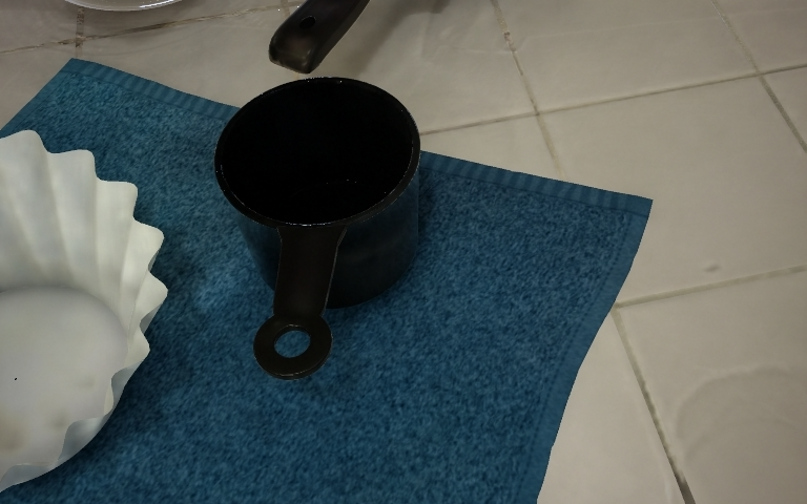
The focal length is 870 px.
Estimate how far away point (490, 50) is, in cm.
44.4
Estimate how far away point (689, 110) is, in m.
0.41
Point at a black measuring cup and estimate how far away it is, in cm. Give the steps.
Pixel: (342, 221)
Endpoints: (244, 241), (418, 203)
Apparent size = √((418 − 244)² + (241 − 203)²) = 178 px
True size ≈ 6.7 cm
Depth = focal length × true size ÷ apparent size = 870 × 6.7 ÷ 178 = 32.7 cm
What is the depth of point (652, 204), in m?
0.38
